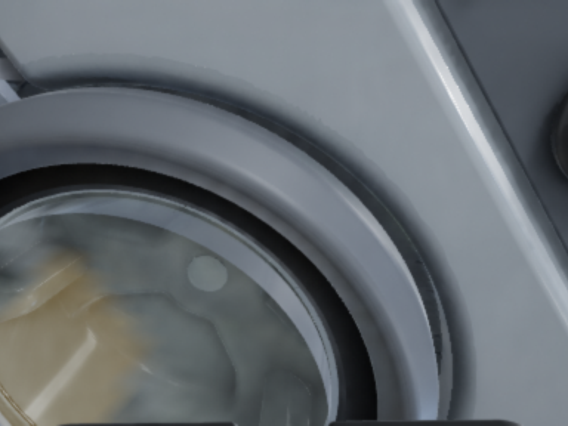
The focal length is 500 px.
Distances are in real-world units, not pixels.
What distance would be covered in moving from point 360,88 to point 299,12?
30 millimetres

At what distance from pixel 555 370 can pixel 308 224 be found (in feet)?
0.38

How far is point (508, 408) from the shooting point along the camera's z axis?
0.664ft

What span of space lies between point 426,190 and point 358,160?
0.084ft

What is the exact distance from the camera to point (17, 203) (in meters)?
0.19

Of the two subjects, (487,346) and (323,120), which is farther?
(487,346)

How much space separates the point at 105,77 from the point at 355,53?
0.283 feet

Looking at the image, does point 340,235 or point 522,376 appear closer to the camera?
point 340,235

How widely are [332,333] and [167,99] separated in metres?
0.10

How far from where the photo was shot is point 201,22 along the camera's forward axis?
162 millimetres

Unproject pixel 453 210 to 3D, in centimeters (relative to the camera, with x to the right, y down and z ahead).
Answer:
(5.8, -0.1, 17.5)

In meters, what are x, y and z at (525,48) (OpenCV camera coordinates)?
(0.079, -0.054, 0.166)

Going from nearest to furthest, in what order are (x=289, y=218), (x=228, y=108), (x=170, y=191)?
(x=289, y=218)
(x=170, y=191)
(x=228, y=108)

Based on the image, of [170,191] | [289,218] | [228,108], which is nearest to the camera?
[289,218]

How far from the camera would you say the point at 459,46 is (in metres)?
0.17

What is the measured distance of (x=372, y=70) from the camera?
0.16 metres

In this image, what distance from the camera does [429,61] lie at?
159mm

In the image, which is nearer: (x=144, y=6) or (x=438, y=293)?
(x=144, y=6)

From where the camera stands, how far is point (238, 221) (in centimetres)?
18.1

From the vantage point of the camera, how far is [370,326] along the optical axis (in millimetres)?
172

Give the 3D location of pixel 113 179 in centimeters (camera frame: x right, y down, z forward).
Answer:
(-6.2, -1.2, 18.2)

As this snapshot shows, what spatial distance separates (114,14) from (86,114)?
35 mm

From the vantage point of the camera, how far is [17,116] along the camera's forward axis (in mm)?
165
